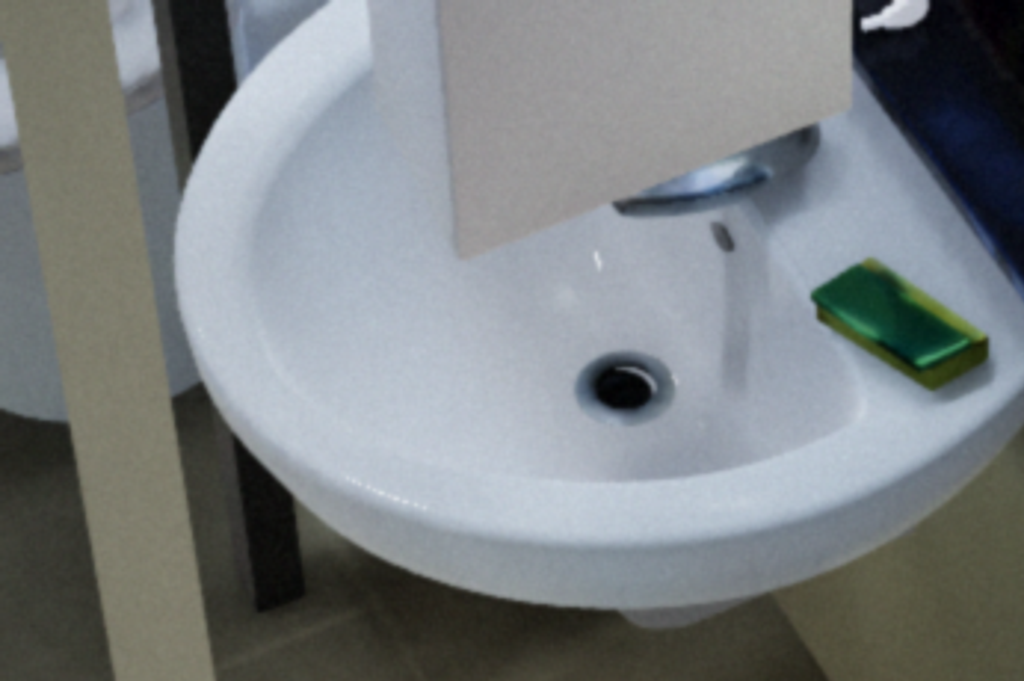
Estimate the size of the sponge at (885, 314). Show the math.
Actual size ~ 10.8 cm
Opposite edges: (832, 279), (967, 369)
Apparent size = sqrt((967 - 832)**2 + (369 - 279)**2) = 162 px
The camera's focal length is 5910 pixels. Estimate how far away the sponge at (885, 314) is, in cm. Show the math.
Depth = focal length * actual size / apparent size = 5910 * 10.8 / 162 = 394.0 cm
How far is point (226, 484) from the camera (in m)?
4.622
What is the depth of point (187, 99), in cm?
425.6
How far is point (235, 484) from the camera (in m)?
4.590
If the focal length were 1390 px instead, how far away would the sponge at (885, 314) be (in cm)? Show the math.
Depth = focal length * actual size / apparent size = 1390 * 10.8 / 162 = 92.7 cm
